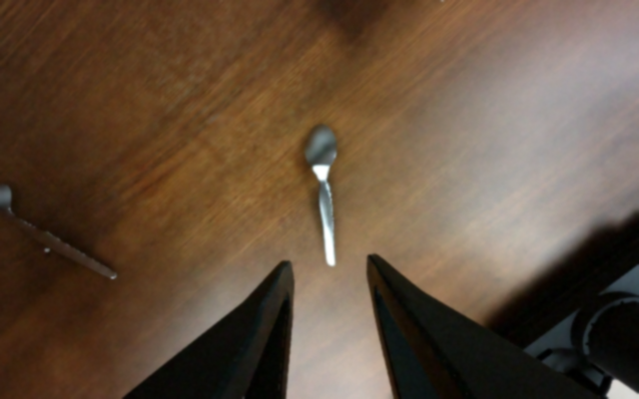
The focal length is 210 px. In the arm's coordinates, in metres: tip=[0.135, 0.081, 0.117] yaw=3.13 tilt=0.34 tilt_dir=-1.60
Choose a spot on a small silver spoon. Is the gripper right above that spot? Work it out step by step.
Small silver spoon: at (5, 194)
Going straight down, the gripper lands at: (325, 224)
Gap right in the picture ≈ -0.284 m
Gap up in the picture ≈ 0.051 m
Picture right, in the arm's axes = (cos(yaw), sin(yaw)) = (cos(3.13), sin(3.13)) = (-1.000, 0.012)
Picture up, in the arm's axes = (-sin(yaw), cos(yaw)) = (-0.012, -1.000)
Move = gap right * picture right + gap up * picture up = -0.284 * (-1.000, 0.012) + 0.051 * (-0.012, -1.000) = (0.283, -0.054) m
Target = tip + move = (0.135, 0.081) + (0.283, -0.054) = (0.418, 0.027) m
Length of the move = sqrt(0.283^2 + (-0.054)^2) = 0.288 m
Lined up (within 0.02 m)? 0.288 >= 0.02, so no
